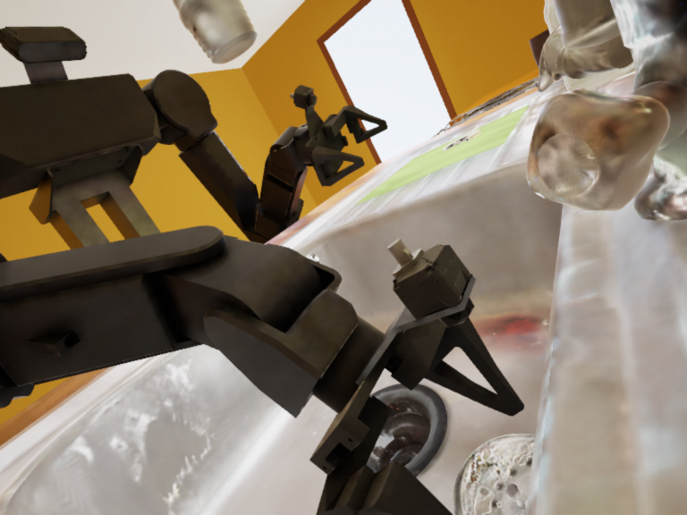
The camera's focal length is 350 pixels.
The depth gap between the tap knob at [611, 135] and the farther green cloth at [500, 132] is 0.42m.
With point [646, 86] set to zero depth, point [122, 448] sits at 0.20m.
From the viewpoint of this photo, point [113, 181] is 0.69m away.
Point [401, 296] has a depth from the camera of 0.16m.
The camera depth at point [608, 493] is 0.07m.
